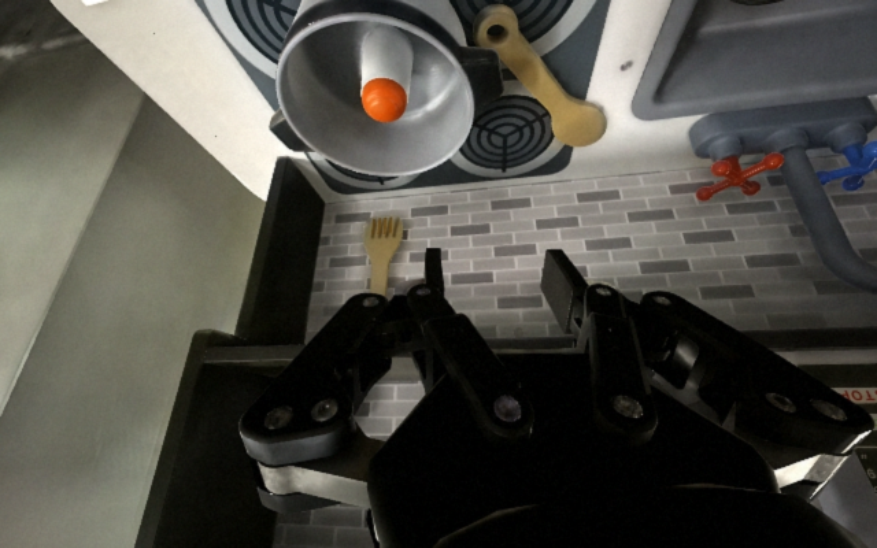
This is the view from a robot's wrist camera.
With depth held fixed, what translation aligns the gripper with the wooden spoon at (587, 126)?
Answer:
Translate 10.7 centimeters right and 4.5 centimeters up.
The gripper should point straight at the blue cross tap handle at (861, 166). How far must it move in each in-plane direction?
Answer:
Shift 30.4 centimeters right and 2.1 centimeters up.
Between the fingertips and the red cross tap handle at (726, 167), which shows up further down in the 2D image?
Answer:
In the 2D image, the fingertips appear further down.
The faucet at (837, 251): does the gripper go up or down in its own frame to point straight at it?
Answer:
It's down.
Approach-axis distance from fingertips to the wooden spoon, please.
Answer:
That'd be 17.9 centimeters.
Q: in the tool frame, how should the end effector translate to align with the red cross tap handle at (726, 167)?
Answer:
That's 20.1 centimeters right and 2.0 centimeters up.
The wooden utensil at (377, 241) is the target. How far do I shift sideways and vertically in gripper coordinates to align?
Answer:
Go 8.7 centimeters left and 7.2 centimeters down.
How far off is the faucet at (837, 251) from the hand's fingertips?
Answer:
27.0 centimeters away.
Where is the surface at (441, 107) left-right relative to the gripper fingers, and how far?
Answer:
My estimate is 1.9 centimeters left.
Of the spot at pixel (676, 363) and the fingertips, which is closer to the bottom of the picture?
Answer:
The spot at pixel (676, 363) is nearer the bottom of the picture than the fingertips.
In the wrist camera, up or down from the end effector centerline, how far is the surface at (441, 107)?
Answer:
That's 6.1 centimeters up, gripper frame.
